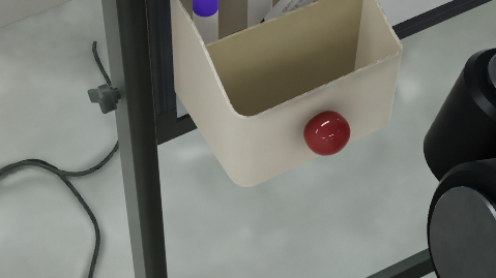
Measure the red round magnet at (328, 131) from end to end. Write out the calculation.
True size ~ 3.0 cm
Endpoints: (307, 146), (346, 120)
Size in the image = sqrt((346 - 307)**2 + (146 - 120)**2) = 47 px
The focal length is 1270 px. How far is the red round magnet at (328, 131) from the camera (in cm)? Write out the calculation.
Distance from the camera = focal length * true size / size in the image = 1270 * 3.0 / 47 = 81.1 cm
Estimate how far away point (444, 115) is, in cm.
54.2
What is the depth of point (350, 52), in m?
0.880
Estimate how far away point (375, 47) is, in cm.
85.6
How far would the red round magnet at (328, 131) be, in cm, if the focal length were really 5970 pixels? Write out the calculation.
Distance from the camera = focal length * true size / size in the image = 5970 * 3.0 / 47 = 381.1 cm
